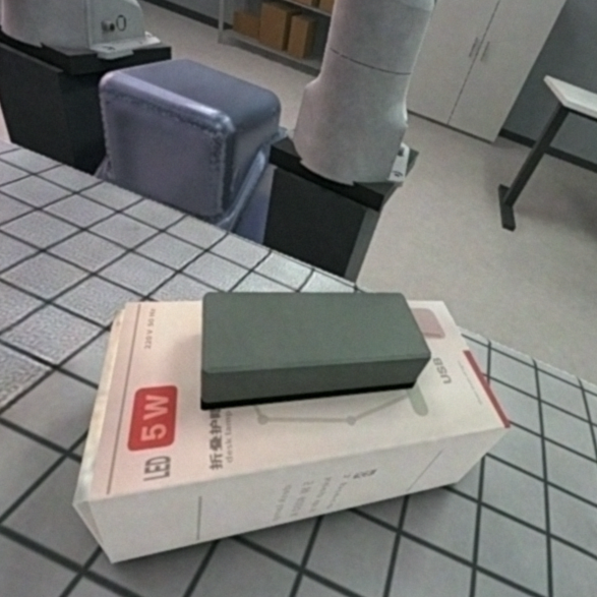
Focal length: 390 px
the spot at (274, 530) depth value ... 23.2 centimeters
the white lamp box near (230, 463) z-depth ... 17.5 centimeters
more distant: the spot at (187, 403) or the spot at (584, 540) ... the spot at (584, 540)
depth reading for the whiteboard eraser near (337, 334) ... 19.3 centimeters
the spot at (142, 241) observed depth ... 38.2 centimeters
